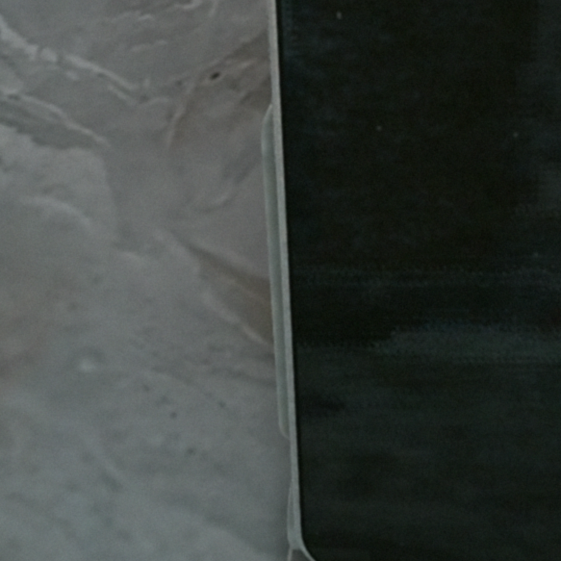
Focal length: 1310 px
1. Seen from the camera, which is farther off, the spot at pixel (59, 261) or the spot at pixel (493, 394)? Reply in plain English.
The spot at pixel (59, 261) is the farther one.
2. Range to the spot at pixel (313, 204) (mm)? Reply in plain English.
It's about 185 mm away.
3. I'm trying to tell which is farther from the camera, the spot at pixel (41, 269) or the spot at pixel (344, 198). Reply in plain English.
The spot at pixel (41, 269) lies farther out.
4. what is distance of the spot at pixel (550, 361) to the camera
Measure in mm. Reply in plain English.
196 mm or so.
